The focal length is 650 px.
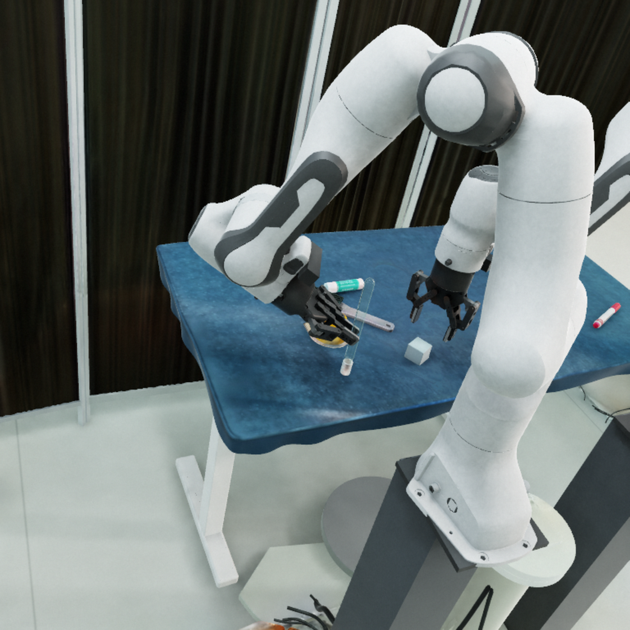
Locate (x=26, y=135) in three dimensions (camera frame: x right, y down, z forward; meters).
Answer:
(-0.610, -0.379, 1.378)

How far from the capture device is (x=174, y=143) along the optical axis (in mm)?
1547

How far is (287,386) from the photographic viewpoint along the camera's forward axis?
1.192 m

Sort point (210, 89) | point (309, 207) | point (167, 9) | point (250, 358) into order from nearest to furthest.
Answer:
point (309, 207) → point (250, 358) → point (167, 9) → point (210, 89)

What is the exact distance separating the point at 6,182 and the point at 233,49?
0.579m

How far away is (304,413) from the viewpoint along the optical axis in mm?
1146

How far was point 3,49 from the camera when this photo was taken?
1.260 m

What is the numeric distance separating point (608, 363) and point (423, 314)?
1.380 feet

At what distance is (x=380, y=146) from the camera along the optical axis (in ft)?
2.795

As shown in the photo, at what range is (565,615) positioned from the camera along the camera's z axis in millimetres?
1568

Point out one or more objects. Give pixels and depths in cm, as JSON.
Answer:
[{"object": "clear test tube", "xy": [366, 296], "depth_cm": 111.1}, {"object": "pale cube", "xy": [421, 350], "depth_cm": 129.4}]

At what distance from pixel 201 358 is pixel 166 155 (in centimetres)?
59.3

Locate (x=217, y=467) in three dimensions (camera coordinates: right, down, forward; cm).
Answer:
(-23.2, 36.5, 155.2)

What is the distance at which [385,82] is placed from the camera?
78.1cm

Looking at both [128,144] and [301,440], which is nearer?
[301,440]

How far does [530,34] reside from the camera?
1.937 meters

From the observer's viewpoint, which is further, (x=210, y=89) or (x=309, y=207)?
(x=210, y=89)

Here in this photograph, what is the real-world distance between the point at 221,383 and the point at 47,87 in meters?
0.723
